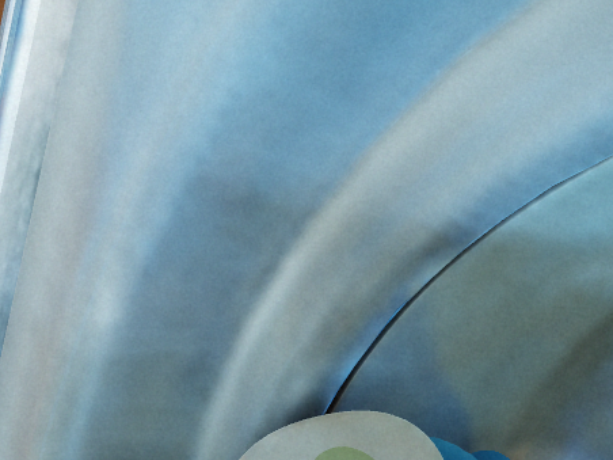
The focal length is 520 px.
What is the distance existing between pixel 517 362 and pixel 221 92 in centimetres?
10.1

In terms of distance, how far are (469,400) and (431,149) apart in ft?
0.267

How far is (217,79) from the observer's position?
6.0cm

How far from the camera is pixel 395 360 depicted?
0.319 ft

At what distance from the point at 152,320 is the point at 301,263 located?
0.025 meters

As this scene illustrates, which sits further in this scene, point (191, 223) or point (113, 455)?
point (113, 455)

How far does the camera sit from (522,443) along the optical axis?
5.87 inches

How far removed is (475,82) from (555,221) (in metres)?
0.029

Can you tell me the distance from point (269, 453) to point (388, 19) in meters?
0.065

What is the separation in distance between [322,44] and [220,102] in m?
0.014

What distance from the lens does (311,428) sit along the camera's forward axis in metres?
0.086

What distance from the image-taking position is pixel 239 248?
82 mm

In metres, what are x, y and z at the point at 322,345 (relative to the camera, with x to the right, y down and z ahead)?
(0.003, 0.018, 0.084)

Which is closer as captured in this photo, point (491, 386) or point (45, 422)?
point (45, 422)

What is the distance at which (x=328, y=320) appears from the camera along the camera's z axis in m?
0.081

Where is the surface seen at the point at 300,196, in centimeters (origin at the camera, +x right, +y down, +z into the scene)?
(-0.1, -0.5, 7.8)

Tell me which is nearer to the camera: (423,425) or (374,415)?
(374,415)

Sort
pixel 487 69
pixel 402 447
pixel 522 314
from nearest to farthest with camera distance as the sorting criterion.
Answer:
1. pixel 487 69
2. pixel 402 447
3. pixel 522 314

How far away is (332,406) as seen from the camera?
98mm

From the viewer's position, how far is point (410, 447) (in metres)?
0.081

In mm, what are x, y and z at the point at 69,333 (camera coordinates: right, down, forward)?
(-37, 16, 85)

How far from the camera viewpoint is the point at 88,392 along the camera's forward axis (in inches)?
3.50

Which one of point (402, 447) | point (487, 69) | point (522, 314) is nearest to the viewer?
point (487, 69)
